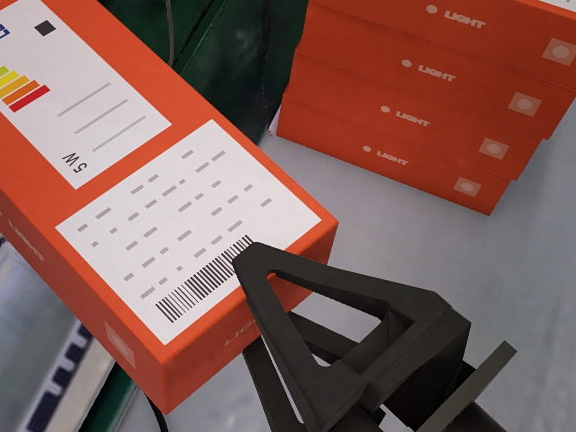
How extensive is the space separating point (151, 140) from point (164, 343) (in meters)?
0.092

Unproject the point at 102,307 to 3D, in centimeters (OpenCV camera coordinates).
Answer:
(-7.1, 3.5, 34.6)

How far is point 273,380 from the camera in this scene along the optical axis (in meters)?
0.387

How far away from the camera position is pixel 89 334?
586 mm

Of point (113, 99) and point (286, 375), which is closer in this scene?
point (286, 375)

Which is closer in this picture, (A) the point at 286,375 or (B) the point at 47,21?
(A) the point at 286,375

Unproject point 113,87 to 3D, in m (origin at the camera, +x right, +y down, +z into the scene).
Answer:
(-0.075, -0.055, 0.391)

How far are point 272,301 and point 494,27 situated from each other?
0.307m

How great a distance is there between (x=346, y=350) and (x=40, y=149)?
0.156 meters

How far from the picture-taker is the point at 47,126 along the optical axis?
378 mm

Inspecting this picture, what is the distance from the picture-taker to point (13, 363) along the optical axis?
21.86 inches

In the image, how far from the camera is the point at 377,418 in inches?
15.20

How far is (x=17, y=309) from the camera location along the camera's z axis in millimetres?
566

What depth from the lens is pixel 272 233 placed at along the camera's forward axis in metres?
0.361

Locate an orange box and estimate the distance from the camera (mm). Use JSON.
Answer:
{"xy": [99, 120], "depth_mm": 382}

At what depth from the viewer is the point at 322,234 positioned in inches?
14.30

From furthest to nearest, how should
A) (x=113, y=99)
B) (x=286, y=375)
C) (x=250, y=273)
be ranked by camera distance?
(x=113, y=99) > (x=250, y=273) > (x=286, y=375)

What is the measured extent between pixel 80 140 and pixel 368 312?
0.138 metres
